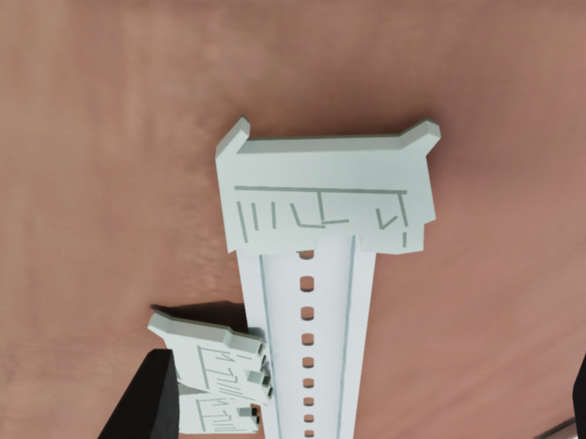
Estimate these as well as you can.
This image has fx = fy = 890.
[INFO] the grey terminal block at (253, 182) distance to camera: 7.5 inches
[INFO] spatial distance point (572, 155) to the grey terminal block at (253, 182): 2.8 inches
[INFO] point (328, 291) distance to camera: 10.1 inches
